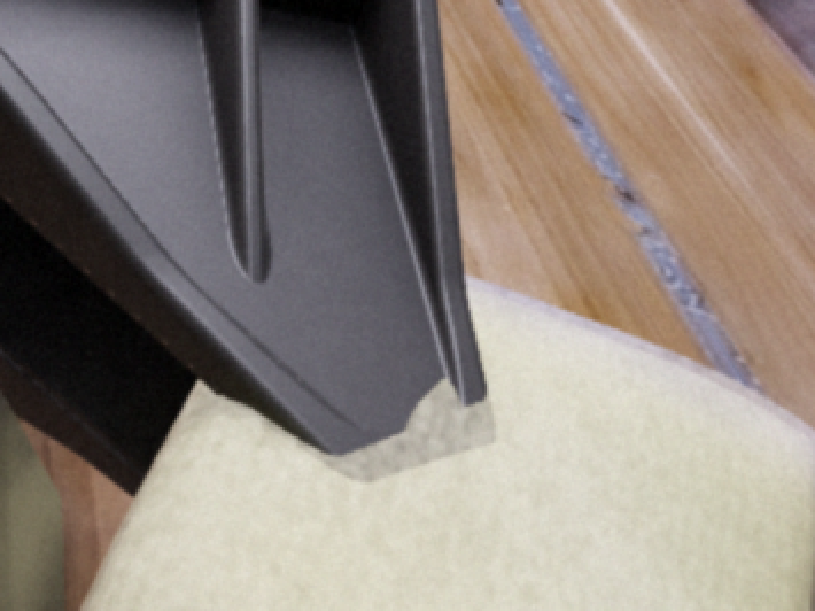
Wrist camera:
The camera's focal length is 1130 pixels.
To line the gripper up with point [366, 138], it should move 11 millimetres left and 35 millimetres up.
